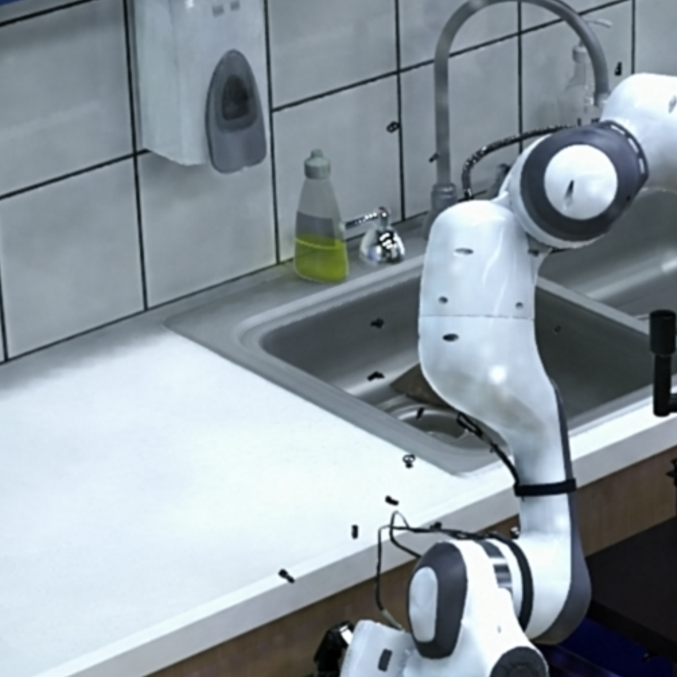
Prompt: how far away is the surface at <159, 116> from the camera in this shot
Measure in centimetres. Number only.
Response: 358

Prompt: How long would a straight line from the dish soap bottle located at <315, 241> to the dispenser bar located at <246, 128> be, in centimetres? Number only.
Response: 22

Prompt: distance the surface at <505, 347> and the surface at <189, 230>
Measure in centimetres. Number only.
Response: 89

Prompt: How far does the camera sit from the dish soap bottle located at <315, 241>, in centimetres? Number only.
Response: 374

Prompt: I want to know how far the dispenser bar located at <246, 128> is from the camera. Measure in centimetres. Number only.
Response: 357

Prompt: Measure the surface at <613, 310> to the surface at <159, 116>, straight line. Measure in centimetres. Number only.
Response: 59

